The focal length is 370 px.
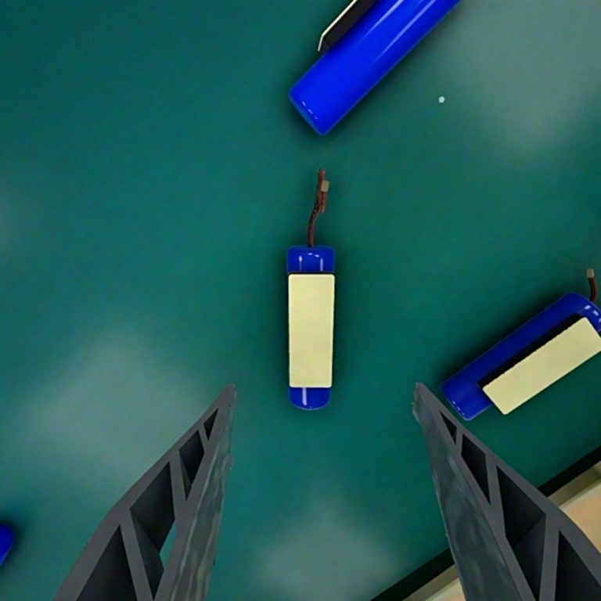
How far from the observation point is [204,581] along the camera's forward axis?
0.240ft

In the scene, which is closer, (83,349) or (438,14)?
(438,14)

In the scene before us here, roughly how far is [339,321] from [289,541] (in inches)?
4.87

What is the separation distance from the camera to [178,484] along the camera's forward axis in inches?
2.79

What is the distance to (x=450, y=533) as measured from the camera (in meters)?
0.079

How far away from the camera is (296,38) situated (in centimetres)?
12.3

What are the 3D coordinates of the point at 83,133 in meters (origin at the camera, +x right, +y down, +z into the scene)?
(-0.078, -0.060, 0.132)

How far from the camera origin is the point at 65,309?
0.499ft

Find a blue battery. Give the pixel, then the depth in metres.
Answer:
(340,88), 0.112 metres

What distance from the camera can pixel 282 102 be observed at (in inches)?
5.08

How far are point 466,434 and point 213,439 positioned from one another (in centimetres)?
5.7

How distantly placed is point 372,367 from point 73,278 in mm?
129

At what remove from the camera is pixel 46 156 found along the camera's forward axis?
0.440ft

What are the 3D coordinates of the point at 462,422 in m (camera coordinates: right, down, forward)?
(0.074, 0.056, 0.169)

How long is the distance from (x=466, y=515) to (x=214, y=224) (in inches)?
4.69

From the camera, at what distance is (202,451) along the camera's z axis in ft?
0.291

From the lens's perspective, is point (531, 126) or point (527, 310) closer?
point (531, 126)
